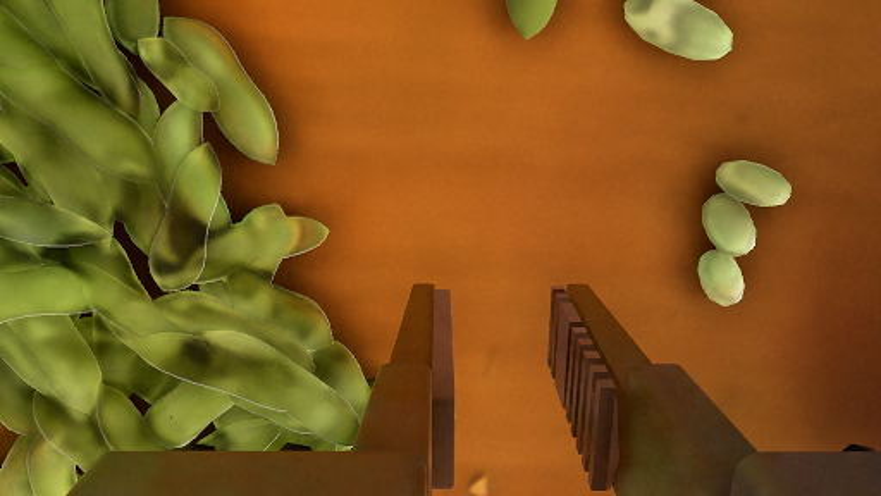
Q: Need to align with the shelled bean at (704, 35): what's my horizontal and vertical correction? Give it in cm. Format: JSON Count right and up as positive.
A: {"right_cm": 4.4, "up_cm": 5.2}
Q: Relative to the gripper, how far over to the left or right is the spot at (116, 276)? Give it in cm. Format: JSON Count right as positive.
A: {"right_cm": -8.5}
Q: Along the gripper's pointing direction, how far is the fingertip plane from the shelled bean at (704, 35)? Give it in cm. Format: JSON
A: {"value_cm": 3.0}
Q: Relative to the gripper, how far over to the left or right is the spot at (291, 231)? Give it in cm. Format: JSON Positive means right.
A: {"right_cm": -4.6}
Q: How far is it, along the gripper's heading, from the fingertips to the spot at (291, 231)? Give it in cm. Format: JSON
A: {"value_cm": 2.9}
Q: How much should the hand move up or down, in its own frame, to line up with the spot at (291, 231)? Give it in cm. Format: JSON Count up as positive.
A: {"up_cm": 1.0}
